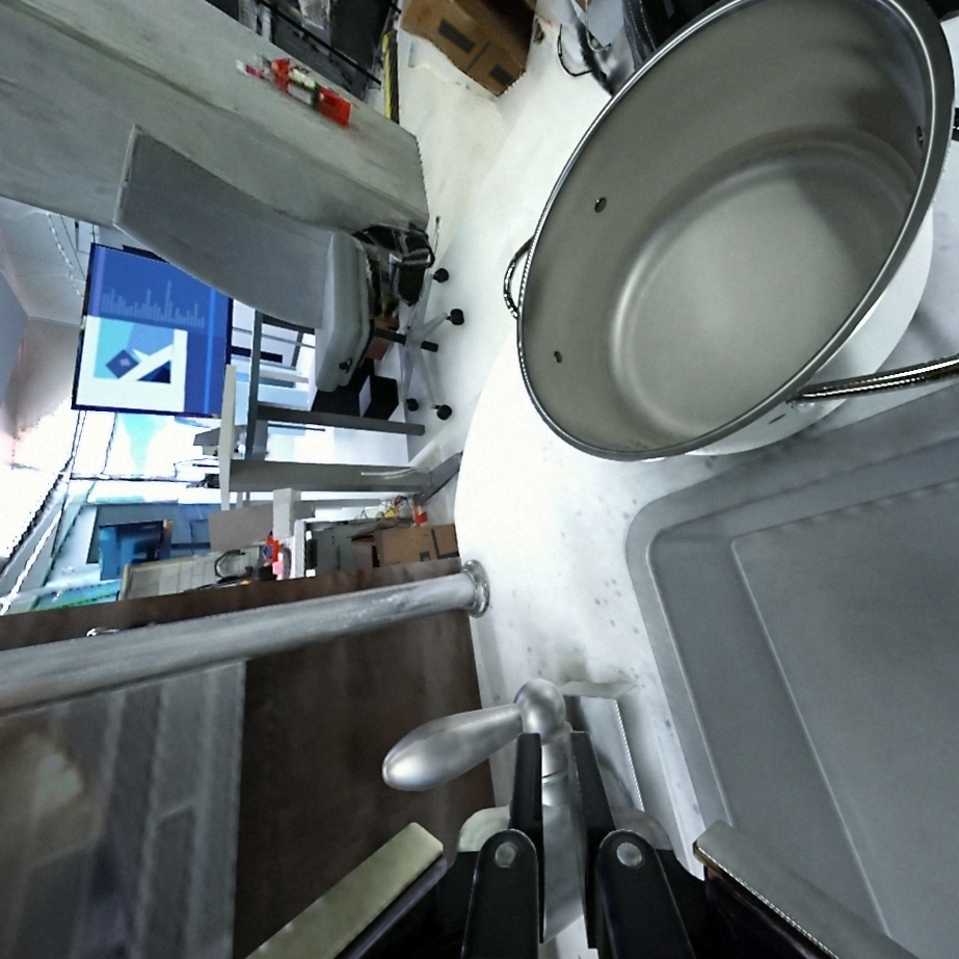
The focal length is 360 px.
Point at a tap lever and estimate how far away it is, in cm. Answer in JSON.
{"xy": [457, 749], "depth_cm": 14.2}
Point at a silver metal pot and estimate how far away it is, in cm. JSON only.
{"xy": [663, 222], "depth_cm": 16.9}
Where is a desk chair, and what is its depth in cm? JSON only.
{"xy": [292, 281], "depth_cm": 137.1}
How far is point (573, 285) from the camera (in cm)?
17.3
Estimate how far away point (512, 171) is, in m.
1.333
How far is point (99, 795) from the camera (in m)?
0.151
